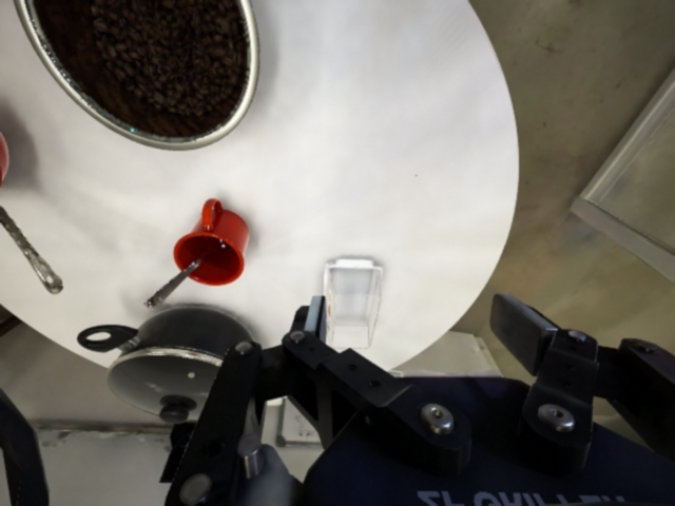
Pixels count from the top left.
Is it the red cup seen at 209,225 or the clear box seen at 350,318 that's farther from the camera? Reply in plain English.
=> Given the red cup seen at 209,225 and the clear box seen at 350,318, the farther one from the lens is the clear box.
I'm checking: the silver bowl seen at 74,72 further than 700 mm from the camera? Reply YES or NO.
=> NO.
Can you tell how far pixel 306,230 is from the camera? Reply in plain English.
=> The camera is separated from pixel 306,230 by 479 mm.
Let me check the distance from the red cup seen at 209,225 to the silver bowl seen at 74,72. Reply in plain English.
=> The direct distance between the red cup seen at 209,225 and the silver bowl seen at 74,72 works out to 192 mm.
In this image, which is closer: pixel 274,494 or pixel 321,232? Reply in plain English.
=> Of pixel 274,494 and pixel 321,232, the shallower in depth is pixel 274,494.
